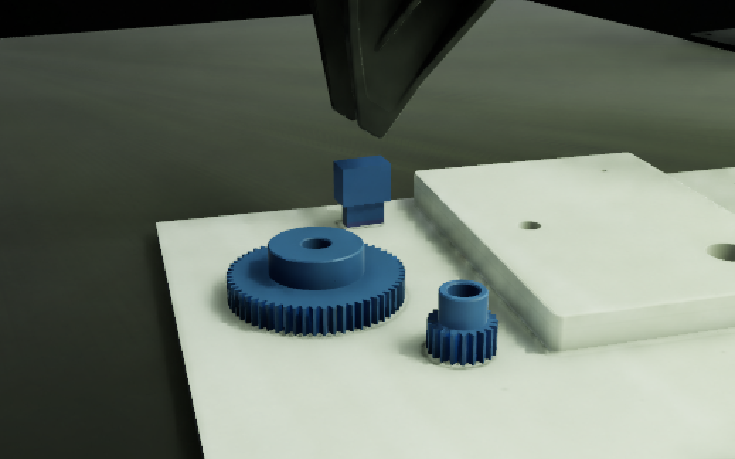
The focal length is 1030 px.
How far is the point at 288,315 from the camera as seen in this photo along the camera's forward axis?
1.093 ft

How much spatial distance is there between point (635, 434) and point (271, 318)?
12.2 cm

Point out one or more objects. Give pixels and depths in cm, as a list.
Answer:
- blue rectangular block [363,191]: 41.9 cm

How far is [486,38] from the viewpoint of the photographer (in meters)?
0.833

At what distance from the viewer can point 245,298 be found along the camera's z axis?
33.9 centimetres

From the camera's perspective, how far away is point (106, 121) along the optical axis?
0.605m

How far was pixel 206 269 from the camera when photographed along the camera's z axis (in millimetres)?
385

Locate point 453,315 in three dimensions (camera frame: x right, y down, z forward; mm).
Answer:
(26, 26, 314)

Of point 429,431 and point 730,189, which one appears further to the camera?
point 730,189

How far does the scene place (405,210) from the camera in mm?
443

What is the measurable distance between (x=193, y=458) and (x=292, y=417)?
0.096 ft

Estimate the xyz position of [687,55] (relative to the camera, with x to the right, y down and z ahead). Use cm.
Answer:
(24.1, -13.1, 77.0)

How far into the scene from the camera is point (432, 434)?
0.280 m

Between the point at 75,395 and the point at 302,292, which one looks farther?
the point at 302,292

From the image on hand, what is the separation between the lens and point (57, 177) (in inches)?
20.01

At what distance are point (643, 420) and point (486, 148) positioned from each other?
28.3 centimetres

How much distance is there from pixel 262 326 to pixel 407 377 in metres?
0.057

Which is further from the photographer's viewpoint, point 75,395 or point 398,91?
point 398,91
